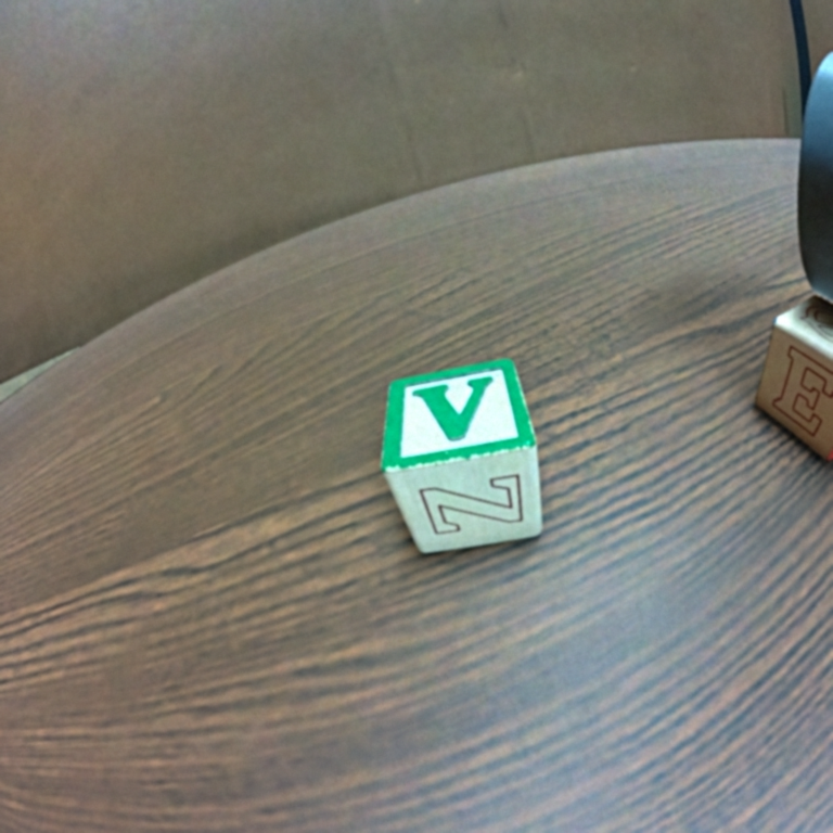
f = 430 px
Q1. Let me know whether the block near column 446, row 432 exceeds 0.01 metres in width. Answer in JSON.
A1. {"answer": true}

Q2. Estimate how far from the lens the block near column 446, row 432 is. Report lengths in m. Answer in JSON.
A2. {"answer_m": 0.083}

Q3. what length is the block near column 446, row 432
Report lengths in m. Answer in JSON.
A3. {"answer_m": 0.040}

